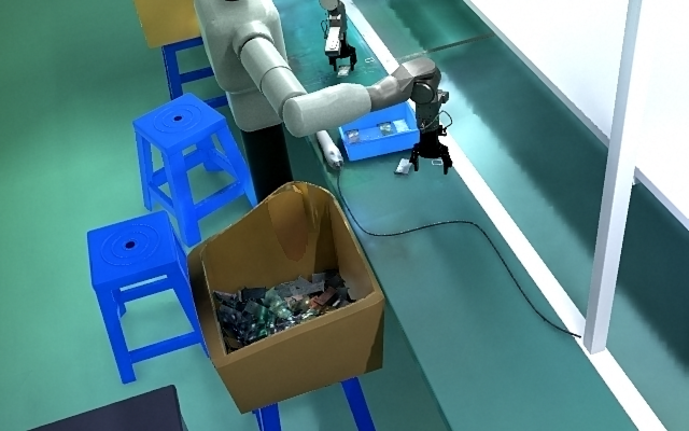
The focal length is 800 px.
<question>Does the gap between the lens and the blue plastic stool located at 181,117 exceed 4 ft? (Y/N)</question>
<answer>Y</answer>
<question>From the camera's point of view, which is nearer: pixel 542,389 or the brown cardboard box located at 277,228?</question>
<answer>pixel 542,389</answer>
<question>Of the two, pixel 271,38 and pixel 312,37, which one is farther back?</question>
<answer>pixel 312,37</answer>
